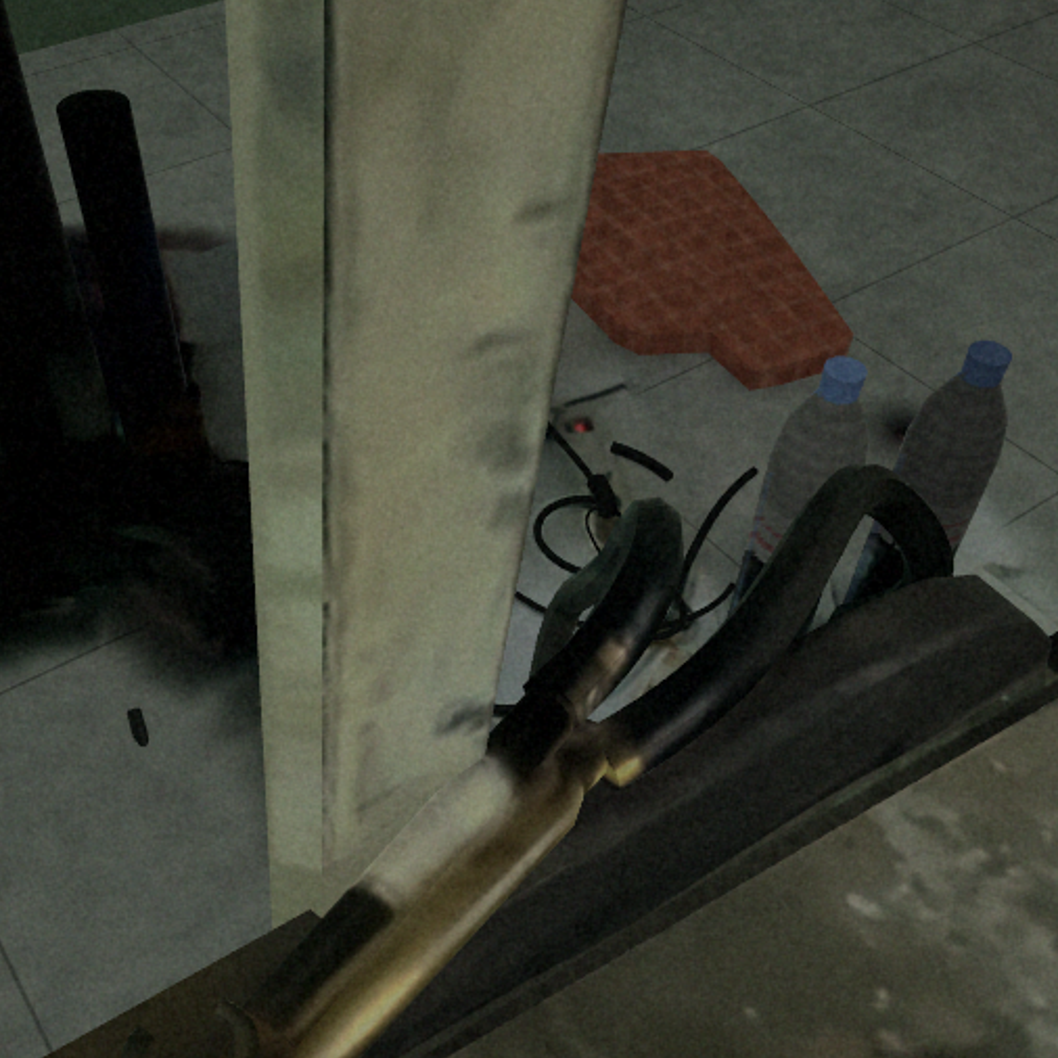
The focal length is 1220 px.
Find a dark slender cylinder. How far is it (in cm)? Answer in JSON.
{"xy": [172, 427], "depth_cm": 128.9}
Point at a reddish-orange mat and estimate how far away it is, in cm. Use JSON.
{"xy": [766, 310], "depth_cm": 152.9}
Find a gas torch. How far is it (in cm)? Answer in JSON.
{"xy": [327, 994], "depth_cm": 18.1}
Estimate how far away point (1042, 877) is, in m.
0.259
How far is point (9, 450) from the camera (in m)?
1.229
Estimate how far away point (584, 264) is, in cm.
159.5
